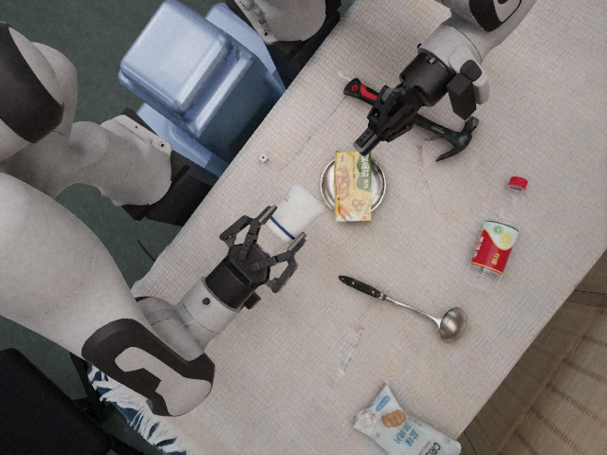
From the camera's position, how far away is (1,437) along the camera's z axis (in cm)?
130.9

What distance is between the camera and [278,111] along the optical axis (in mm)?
957

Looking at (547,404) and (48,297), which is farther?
(547,404)

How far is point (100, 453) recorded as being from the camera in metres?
1.26

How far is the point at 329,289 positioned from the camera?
90.5cm

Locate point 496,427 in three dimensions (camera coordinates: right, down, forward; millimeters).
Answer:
(491, 511, 1087)

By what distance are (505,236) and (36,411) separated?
140.2 centimetres

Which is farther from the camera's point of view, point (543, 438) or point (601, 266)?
point (601, 266)

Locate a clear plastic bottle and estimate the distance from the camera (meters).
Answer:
(499,229), 0.806 meters

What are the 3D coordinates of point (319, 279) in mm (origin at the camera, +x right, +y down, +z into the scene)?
(33, 110, 910)

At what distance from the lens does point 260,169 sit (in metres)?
0.95

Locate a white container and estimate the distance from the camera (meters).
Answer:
[288, 226], 0.681 meters

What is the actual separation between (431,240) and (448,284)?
0.316 feet

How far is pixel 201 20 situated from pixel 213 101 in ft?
0.59

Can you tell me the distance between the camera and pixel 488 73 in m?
0.90

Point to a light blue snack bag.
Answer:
(401, 436)

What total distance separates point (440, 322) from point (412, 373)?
0.13m

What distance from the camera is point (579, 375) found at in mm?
879

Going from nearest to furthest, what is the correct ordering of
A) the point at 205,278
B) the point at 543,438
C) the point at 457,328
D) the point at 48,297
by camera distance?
the point at 48,297 < the point at 205,278 < the point at 457,328 < the point at 543,438

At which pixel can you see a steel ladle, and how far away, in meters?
(448, 328), 0.819 meters

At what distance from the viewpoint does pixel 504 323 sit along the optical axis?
846mm
